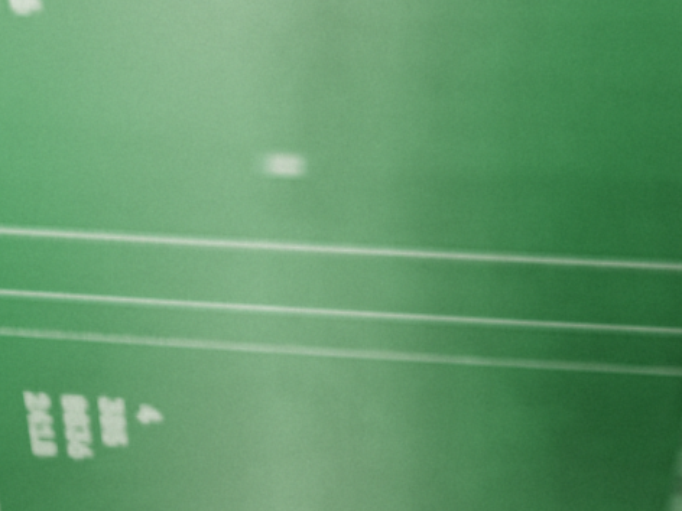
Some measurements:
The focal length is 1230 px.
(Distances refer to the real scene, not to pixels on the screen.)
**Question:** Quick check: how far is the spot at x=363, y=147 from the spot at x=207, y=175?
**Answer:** 1.1 centimetres.

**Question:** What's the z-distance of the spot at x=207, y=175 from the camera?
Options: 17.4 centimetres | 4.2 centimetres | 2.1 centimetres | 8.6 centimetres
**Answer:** 8.6 centimetres

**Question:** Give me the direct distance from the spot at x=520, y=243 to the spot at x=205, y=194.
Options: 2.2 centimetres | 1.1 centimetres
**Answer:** 2.2 centimetres

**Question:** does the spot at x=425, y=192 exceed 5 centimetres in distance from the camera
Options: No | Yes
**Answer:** Yes

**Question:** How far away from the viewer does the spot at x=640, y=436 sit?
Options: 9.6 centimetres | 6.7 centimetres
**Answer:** 9.6 centimetres

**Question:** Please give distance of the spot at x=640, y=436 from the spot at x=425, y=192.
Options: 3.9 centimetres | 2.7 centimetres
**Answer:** 2.7 centimetres

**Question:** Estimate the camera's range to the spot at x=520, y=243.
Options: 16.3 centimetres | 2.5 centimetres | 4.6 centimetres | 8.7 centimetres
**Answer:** 8.7 centimetres

